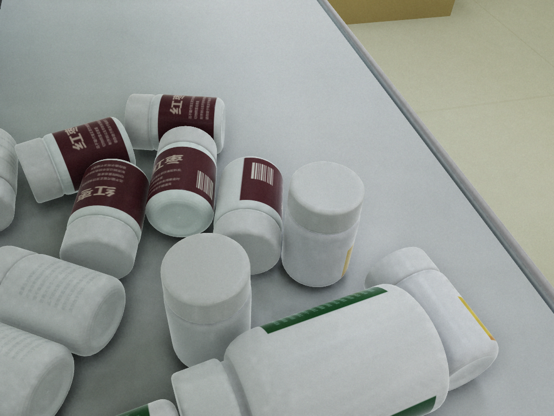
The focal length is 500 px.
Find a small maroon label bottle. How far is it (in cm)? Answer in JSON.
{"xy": [188, 193], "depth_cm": 23.4}
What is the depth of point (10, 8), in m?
0.42
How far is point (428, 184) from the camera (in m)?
0.29
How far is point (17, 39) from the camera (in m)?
0.38
